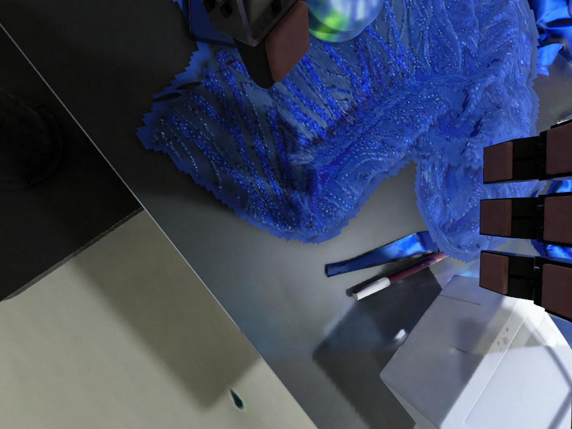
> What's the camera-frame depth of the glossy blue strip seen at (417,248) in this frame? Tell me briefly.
Depth: 353 millimetres.
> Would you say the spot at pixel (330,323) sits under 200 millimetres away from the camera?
nope
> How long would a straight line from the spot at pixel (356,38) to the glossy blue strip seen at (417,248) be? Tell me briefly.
approx 272 millimetres
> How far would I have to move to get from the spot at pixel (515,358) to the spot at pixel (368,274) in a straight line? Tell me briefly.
149 millimetres or so.
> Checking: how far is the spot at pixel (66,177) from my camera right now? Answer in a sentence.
It's roughly 478 millimetres from the lens.
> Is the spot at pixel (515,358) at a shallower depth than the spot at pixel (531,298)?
nope
